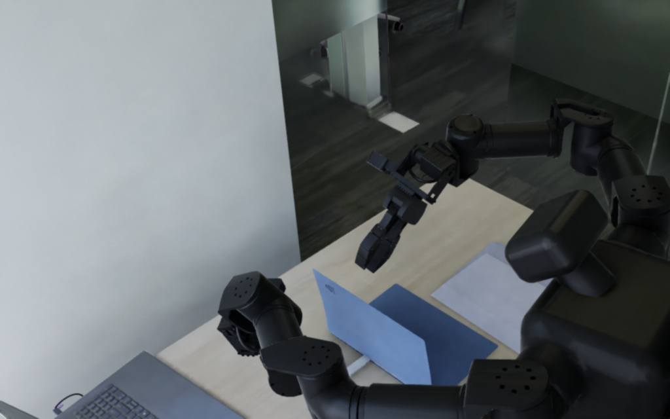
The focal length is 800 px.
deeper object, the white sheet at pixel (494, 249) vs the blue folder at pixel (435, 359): the white sheet
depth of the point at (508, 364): 1.1 metres
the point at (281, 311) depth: 1.4 metres
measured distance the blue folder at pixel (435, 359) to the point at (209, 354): 0.5 metres
